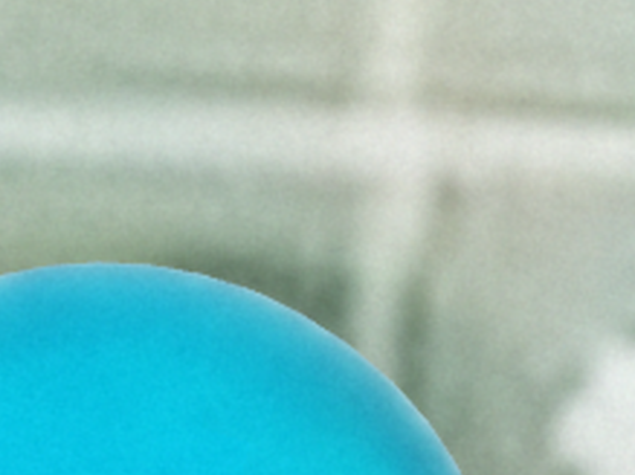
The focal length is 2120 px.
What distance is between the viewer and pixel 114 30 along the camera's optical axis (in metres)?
0.185

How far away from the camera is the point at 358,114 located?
0.189 metres

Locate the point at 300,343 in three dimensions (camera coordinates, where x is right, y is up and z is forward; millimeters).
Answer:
(-1, -8, 153)

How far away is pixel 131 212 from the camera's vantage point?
0.188 m

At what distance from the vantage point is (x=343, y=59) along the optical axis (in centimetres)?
18.7

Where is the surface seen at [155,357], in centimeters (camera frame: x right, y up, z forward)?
(-1.1, -0.8, 14.5)

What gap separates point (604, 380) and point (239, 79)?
0.044 metres

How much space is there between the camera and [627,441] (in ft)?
0.648

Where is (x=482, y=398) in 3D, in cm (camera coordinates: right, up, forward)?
(1.5, -1.5, 19.5)

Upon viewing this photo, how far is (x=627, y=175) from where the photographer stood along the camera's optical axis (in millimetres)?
192

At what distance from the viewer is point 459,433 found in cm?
19.6

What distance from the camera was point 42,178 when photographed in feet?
0.612

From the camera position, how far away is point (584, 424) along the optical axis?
0.645 feet
